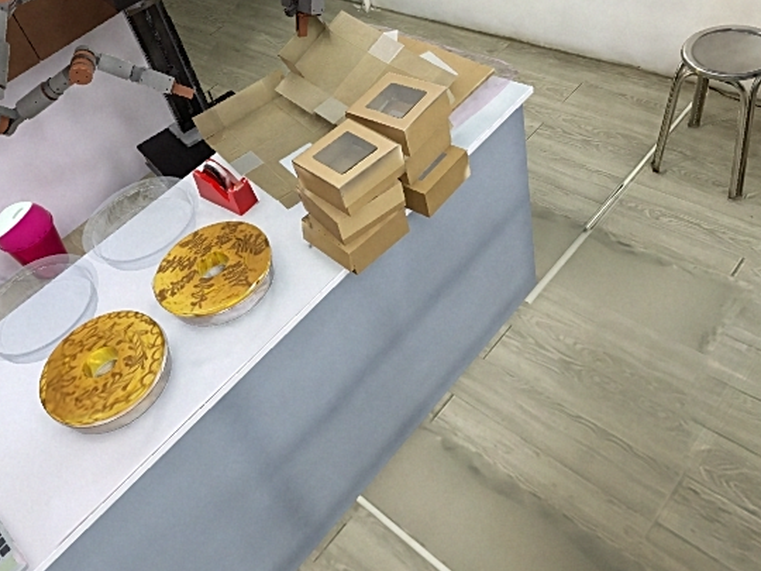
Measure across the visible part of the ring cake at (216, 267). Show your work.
Actual span ≈ 27.2 cm
Endpoints: (156, 297), (269, 241)
Span in the image = √((269 - 156)² + (297 - 241)²) = 126 px
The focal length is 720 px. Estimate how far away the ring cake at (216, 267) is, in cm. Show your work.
Depth = focal length × actual span / span in the image = 720 × 27.2 / 126 = 155.4 cm
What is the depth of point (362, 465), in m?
2.007
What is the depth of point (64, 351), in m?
1.504
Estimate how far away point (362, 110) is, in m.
1.600
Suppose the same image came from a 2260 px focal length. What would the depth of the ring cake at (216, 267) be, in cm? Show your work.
Depth = focal length × actual span / span in the image = 2260 × 27.2 / 126 = 487.9 cm
